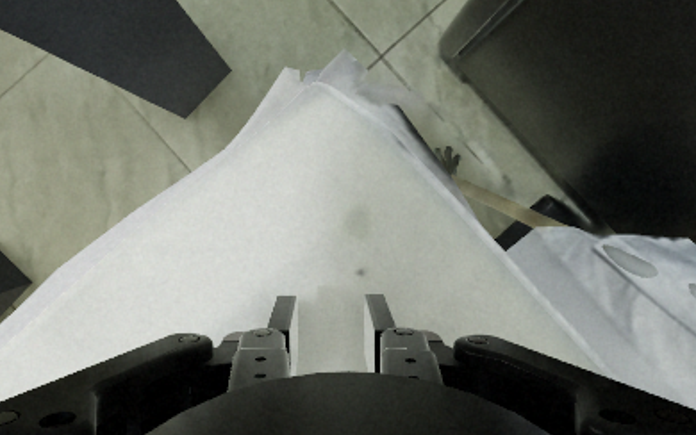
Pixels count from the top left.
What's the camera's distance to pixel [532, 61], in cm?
Roughly 74.9 cm from the viewpoint.
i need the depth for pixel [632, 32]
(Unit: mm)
Around 536 mm.
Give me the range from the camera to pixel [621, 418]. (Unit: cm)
Its depth is about 10.2 cm.
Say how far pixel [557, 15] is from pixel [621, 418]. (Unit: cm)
Looks like 60.7 cm.
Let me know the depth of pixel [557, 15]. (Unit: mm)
The camera is 612 mm from pixel [557, 15].
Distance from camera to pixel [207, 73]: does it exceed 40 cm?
Yes.
